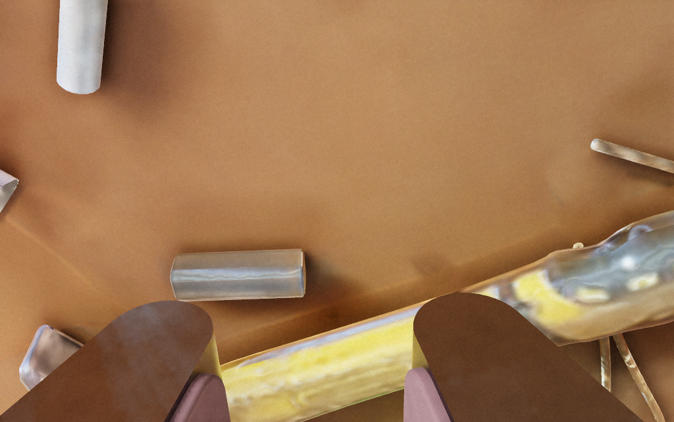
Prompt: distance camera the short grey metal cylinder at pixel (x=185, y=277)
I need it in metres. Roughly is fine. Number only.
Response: 0.20

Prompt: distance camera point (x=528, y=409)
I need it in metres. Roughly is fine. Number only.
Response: 0.10

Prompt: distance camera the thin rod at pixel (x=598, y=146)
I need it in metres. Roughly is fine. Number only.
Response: 0.18

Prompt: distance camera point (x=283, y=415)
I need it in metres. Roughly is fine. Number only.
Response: 0.22

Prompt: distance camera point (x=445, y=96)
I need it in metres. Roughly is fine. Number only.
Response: 0.17

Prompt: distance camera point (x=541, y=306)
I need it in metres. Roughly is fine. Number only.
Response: 0.19

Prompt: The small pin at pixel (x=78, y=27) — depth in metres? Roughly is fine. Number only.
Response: 0.15

